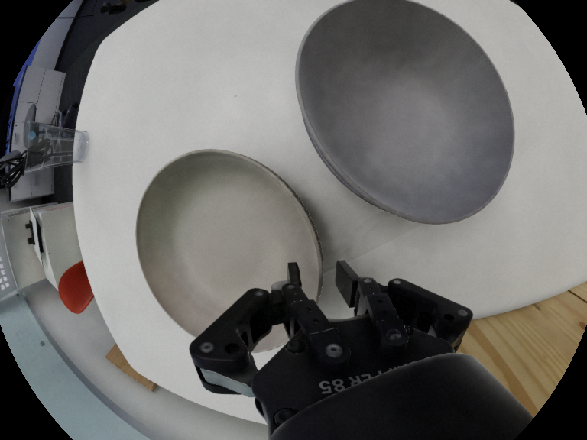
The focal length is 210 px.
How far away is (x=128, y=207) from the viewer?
271 mm

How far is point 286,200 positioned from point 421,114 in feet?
0.512

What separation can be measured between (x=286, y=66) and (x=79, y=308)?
2.624ft

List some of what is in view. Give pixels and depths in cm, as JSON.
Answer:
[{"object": "clear cup", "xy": [70, 145], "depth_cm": 22.8}, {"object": "grey bowl", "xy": [428, 94], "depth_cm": 15.3}]

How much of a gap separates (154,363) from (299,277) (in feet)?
1.633

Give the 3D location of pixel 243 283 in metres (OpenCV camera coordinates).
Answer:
(-0.058, 0.074, 0.237)

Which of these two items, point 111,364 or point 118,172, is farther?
point 111,364

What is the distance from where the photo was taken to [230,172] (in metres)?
0.209

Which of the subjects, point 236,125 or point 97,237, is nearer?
point 236,125

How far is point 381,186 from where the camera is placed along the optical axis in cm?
16.3

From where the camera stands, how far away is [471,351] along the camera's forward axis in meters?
0.152

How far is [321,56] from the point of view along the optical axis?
12.7 centimetres

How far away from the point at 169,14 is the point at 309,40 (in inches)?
13.46

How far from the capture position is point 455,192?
13.4 cm

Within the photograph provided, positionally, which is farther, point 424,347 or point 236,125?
point 236,125

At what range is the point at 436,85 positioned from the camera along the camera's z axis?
0.475ft

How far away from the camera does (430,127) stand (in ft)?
0.527

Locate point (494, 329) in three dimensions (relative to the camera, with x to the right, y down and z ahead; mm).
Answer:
(266, 146, 168)
